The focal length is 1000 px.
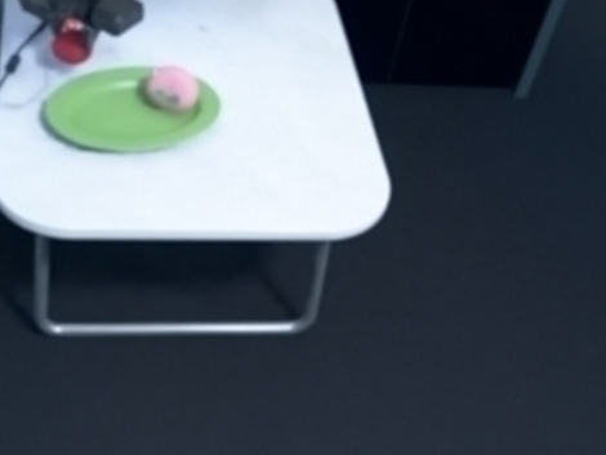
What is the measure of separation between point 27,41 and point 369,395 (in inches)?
27.55

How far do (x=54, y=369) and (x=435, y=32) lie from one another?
0.979m

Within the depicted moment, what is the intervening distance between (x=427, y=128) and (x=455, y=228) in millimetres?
273

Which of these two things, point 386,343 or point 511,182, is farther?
point 511,182

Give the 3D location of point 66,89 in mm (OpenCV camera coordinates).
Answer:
(-308, -179, 1295)

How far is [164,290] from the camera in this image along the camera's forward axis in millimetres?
1541

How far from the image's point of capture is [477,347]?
1.566 meters

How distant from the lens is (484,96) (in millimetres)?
2050

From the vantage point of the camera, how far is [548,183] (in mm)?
1883

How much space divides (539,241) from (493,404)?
0.385m

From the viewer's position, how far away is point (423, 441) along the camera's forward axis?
142.2 cm

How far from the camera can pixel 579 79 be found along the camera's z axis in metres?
2.151

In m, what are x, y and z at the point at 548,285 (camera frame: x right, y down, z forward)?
(0.412, 0.098, 1.690)

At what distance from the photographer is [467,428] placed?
1451 millimetres

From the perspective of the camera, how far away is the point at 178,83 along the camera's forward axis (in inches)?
50.56
